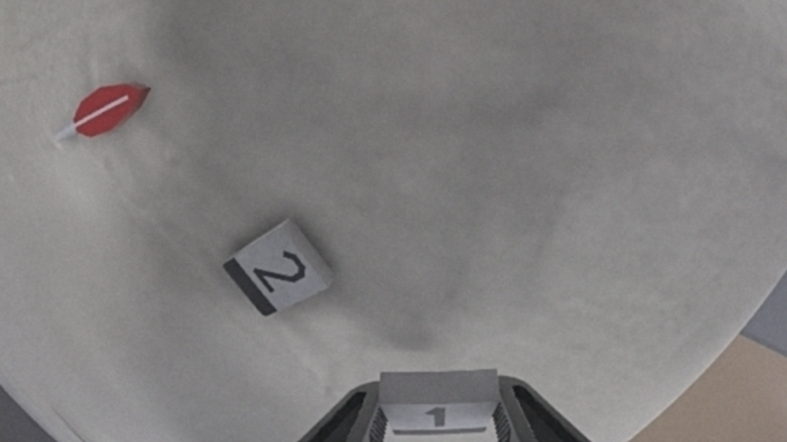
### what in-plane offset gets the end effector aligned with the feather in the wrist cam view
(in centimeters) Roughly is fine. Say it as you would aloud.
twelve centimetres to the left, eight centimetres up

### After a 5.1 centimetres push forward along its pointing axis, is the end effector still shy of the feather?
no

